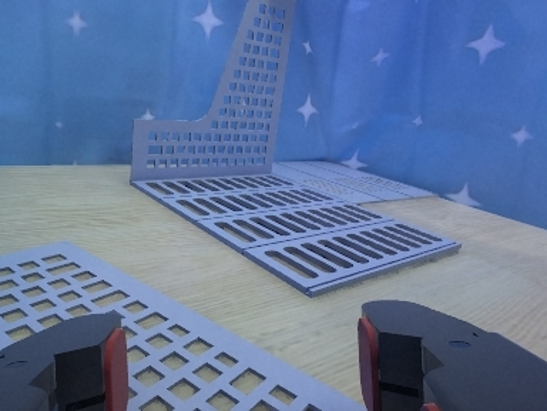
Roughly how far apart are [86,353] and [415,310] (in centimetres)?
12.6

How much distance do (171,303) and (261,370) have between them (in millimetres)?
82

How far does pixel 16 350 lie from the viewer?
5.45 inches

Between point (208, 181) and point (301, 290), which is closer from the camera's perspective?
point (301, 290)

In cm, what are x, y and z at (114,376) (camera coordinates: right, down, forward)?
(-5.8, 6.2, 15.0)

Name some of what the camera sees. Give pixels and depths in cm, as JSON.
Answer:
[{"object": "slotted rectangular panel", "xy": [324, 209], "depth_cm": 55.2}]

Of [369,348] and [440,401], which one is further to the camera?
[369,348]

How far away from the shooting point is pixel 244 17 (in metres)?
0.584

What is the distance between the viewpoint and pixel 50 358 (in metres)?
0.125

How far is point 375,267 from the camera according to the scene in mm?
385

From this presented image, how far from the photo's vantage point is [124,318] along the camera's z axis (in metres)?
0.248

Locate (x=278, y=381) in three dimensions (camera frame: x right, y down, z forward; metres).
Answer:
(0.002, 0.092, 0.219)

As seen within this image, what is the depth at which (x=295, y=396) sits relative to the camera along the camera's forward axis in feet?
0.694

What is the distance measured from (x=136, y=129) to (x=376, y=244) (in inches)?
12.83

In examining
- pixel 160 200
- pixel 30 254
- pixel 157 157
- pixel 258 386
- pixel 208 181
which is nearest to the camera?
pixel 258 386

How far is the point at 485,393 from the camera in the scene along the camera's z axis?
9.7 centimetres

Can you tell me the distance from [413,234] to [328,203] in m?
0.126

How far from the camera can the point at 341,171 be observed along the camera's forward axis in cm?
86.1
